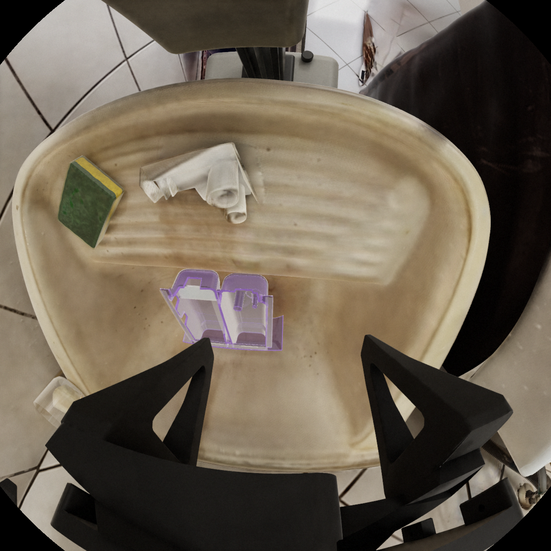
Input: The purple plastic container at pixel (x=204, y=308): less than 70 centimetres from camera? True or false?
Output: true
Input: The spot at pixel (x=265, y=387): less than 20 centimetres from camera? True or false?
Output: false
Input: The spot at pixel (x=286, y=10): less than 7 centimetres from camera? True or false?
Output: false
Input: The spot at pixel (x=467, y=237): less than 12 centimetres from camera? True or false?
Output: false
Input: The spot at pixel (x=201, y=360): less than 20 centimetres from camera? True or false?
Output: true
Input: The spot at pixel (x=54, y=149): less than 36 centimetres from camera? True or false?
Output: true
